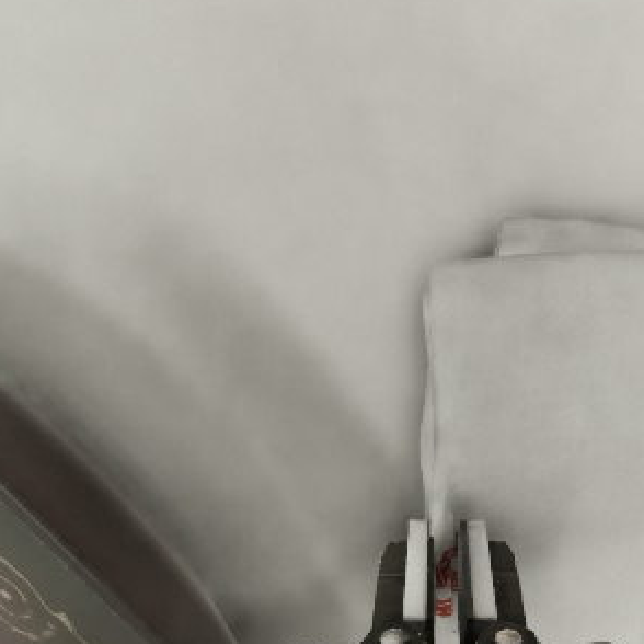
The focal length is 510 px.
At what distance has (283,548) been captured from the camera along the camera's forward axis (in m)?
0.15

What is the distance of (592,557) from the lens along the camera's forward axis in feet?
0.37

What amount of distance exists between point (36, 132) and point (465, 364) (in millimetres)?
135

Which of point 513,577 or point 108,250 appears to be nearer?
point 513,577

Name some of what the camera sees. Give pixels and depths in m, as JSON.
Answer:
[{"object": "dark pan", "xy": [27, 537], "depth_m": 0.168}]

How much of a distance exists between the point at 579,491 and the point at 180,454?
113 millimetres

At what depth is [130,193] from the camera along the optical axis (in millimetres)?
126

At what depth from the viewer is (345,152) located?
0.11 m

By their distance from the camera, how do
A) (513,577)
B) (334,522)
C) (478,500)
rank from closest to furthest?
(513,577) → (478,500) → (334,522)

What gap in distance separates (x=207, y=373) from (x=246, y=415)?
0.02 m

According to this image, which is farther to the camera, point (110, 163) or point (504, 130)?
point (110, 163)

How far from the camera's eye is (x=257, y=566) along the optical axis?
15.2cm

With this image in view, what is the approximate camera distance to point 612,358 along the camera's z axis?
0.326 ft

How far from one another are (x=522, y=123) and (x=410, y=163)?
2.6 cm

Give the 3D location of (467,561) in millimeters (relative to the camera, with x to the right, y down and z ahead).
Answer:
(32, 53, 100)

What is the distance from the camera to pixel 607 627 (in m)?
0.12

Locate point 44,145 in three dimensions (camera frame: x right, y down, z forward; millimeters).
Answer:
(-80, -54, 127)

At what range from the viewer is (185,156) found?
0.12 m
